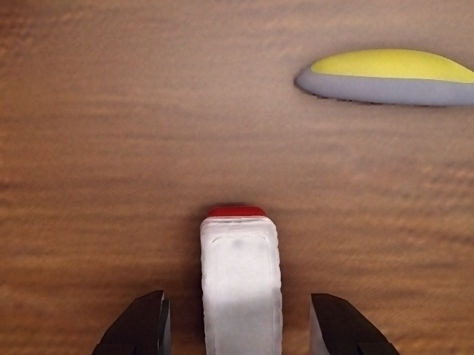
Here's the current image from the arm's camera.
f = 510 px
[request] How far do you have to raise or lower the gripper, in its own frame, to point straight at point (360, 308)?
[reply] 1.0 cm down
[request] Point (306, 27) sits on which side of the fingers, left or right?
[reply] right
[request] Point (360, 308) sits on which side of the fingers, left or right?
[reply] right
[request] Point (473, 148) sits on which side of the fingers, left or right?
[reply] right
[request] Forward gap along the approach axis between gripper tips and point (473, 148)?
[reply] 4.0 cm
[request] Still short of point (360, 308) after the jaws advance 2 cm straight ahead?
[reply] yes
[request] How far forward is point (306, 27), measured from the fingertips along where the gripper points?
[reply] 4.0 cm
